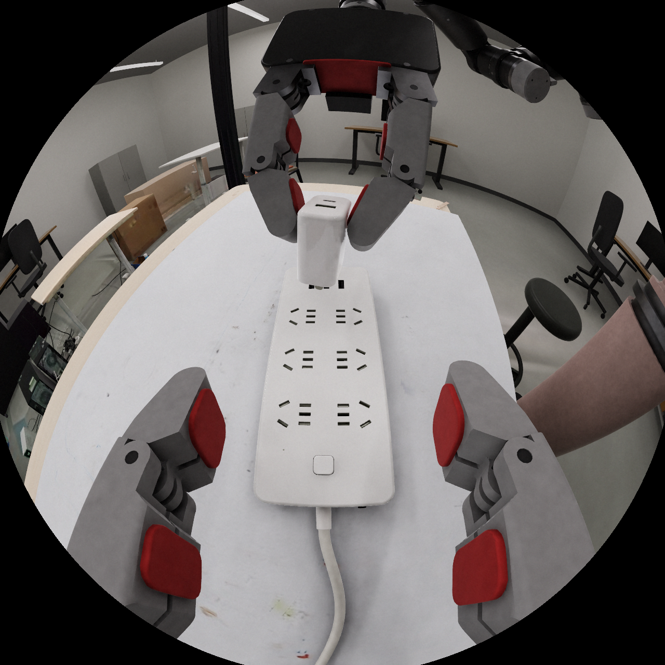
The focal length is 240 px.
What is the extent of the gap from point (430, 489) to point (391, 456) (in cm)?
5.3

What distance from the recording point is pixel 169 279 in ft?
0.923

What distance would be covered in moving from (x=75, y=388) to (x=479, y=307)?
20.68 inches

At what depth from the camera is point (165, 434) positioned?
0.063 meters

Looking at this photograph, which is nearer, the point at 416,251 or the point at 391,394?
the point at 391,394

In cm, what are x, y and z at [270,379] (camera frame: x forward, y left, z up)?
(16.2, 4.4, -3.3)

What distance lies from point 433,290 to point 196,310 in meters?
0.281

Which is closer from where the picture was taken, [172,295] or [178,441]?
[178,441]

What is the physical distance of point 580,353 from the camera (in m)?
0.221

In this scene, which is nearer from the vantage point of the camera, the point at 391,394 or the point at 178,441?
the point at 178,441

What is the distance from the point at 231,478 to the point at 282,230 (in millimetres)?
176

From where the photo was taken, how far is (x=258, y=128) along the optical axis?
4.52 inches

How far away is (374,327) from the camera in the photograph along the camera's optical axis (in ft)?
0.625

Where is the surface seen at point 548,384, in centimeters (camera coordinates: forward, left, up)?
(28.1, -37.3, -9.0)

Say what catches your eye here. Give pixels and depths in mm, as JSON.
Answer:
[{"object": "round stool", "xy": [561, 319], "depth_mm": 488}, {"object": "white power strip cord", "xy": [326, 548], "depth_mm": 103}, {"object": "white wall charger", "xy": [318, 240], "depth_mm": 130}]

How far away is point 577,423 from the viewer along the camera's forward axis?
19.4cm

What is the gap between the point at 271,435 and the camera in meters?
0.138

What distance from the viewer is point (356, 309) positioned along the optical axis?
0.203 meters
